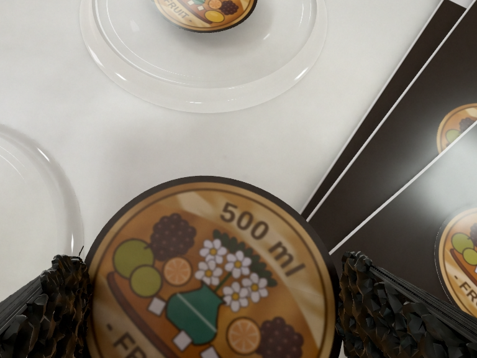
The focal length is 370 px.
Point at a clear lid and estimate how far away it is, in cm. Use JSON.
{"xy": [141, 47], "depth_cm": 20.8}
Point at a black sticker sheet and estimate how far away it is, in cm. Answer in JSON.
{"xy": [418, 56], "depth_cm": 21.4}
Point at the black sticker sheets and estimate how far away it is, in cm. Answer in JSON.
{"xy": [438, 93], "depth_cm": 20.2}
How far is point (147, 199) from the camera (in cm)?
9.8
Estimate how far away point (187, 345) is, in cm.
8.6
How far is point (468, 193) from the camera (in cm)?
17.9
